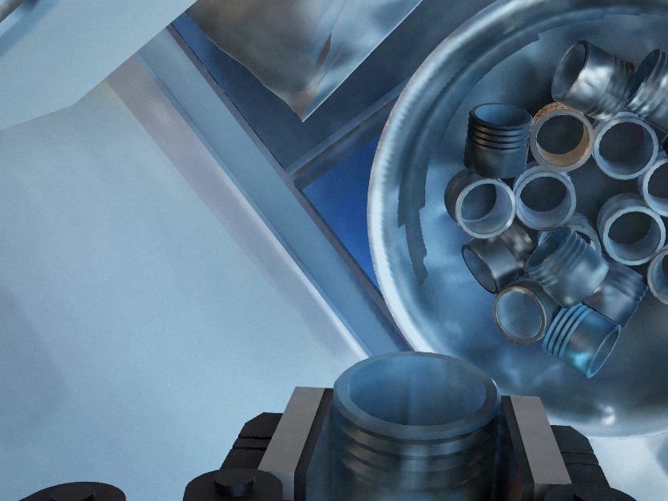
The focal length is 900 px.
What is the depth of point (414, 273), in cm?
39.6
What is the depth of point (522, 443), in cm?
13.1
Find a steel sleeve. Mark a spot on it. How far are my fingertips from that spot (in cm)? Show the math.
Where the fingertips would meet: at (414, 460), depth ≈ 15.1 cm
Steel sleeve: at (433, 431), depth ≈ 13.9 cm
Forward = object depth - fingertip depth = 13.9 - 15.1 = -1.2 cm
Right of the fingertips ≈ 0.3 cm
Down from the fingertips ≈ -0.7 cm
Total distance = sqrt(forward^2 + right^2 + down^2) = sqrt((-1.2)^2 + 0.3^2 + (-0.7)^2) = 1.4 cm
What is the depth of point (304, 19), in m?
0.345
